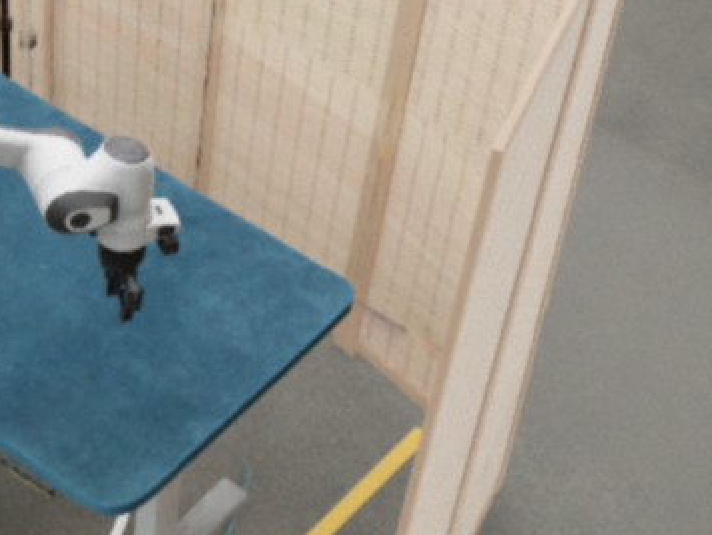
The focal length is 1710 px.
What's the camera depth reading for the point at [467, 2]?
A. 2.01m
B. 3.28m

B. 3.28m

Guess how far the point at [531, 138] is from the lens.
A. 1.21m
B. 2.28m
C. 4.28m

B. 2.28m

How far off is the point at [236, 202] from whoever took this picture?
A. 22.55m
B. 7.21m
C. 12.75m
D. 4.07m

D. 4.07m

